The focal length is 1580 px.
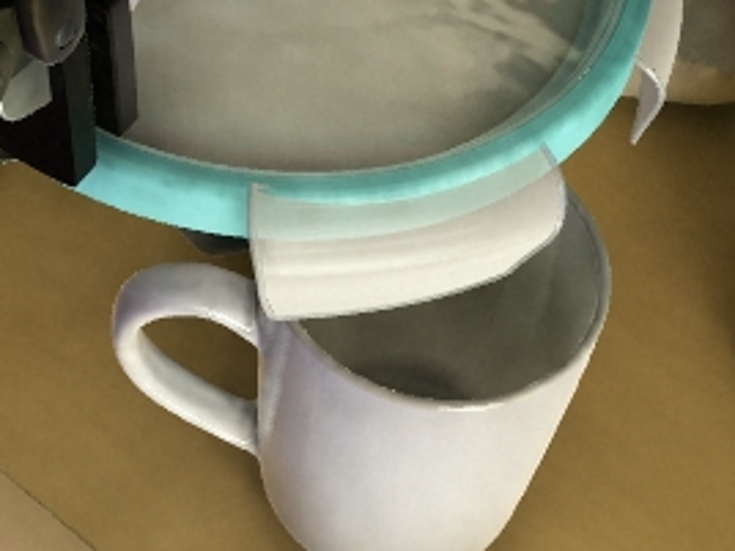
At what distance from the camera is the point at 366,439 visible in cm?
39.8

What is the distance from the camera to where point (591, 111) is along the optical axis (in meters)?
0.315

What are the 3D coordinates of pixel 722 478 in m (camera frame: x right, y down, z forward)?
(0.118, 0.067, 0.515)

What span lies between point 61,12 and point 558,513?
0.979ft

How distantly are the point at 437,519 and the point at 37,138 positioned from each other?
0.619 feet

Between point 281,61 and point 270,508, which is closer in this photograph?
point 281,61

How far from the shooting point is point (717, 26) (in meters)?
0.572

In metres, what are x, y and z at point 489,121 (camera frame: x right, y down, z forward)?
(0.025, -0.031, 0.320)

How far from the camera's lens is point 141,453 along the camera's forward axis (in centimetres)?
50.0

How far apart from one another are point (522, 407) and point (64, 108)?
156mm

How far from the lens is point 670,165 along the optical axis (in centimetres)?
58.9

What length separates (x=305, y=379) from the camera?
15.57 inches

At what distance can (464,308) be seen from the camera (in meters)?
0.485

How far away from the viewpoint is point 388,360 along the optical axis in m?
0.516

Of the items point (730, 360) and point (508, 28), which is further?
point (730, 360)

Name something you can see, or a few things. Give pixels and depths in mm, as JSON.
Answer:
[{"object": "tall mug", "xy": [382, 398], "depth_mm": 380}]

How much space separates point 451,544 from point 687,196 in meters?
0.193
